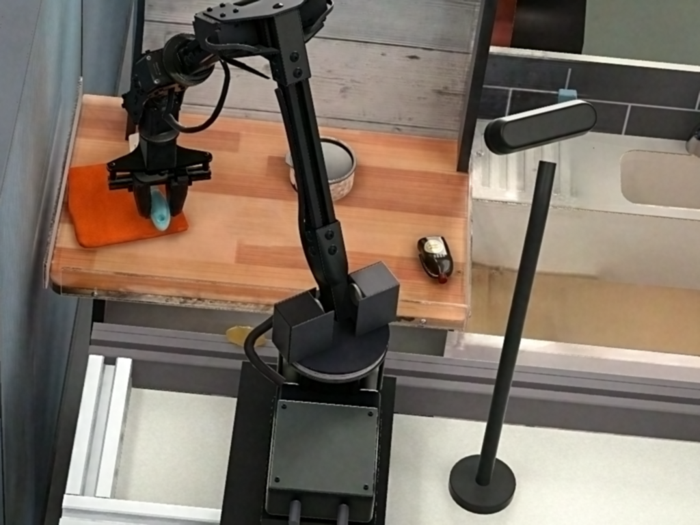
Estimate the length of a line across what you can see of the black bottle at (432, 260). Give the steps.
Physical span ≈ 3.0 cm
Endpoints: (421, 264), (451, 254)
Apparent span = √((451 - 421)² + (264 - 254)²) = 32 px
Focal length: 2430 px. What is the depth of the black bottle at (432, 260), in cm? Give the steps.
Distance from the camera = focal length · physical span / apparent span = 2430 · 3.0 / 32 = 227.8 cm
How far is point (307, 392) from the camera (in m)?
2.092
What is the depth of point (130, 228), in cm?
237.2
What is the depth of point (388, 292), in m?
2.070
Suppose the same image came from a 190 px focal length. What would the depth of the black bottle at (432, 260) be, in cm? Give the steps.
Distance from the camera = focal length · physical span / apparent span = 190 · 3.0 / 32 = 17.8 cm
